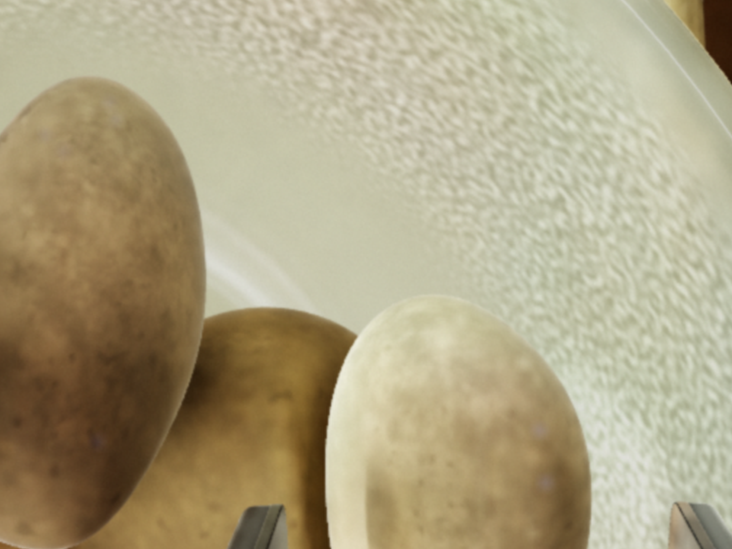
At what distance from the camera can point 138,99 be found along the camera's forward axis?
0.20m

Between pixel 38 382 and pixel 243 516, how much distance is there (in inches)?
1.47

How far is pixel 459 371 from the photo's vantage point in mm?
181

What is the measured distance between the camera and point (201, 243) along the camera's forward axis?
200 millimetres

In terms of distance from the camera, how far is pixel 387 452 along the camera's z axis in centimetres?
18.2

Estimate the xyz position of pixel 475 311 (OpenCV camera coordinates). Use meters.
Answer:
(0.019, 0.006, 0.192)

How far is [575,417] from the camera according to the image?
0.19m

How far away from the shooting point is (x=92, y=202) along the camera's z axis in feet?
0.60

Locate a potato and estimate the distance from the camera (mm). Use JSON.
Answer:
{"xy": [410, 509], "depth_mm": 181}

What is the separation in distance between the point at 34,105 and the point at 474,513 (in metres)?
0.10

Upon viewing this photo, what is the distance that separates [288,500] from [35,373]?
5.2cm

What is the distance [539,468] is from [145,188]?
0.08 metres

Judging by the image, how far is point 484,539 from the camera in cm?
18.0

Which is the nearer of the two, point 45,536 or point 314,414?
point 45,536

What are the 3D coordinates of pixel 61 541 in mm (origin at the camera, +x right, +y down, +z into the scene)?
(-47, 41, 177)

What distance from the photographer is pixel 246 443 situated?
202mm
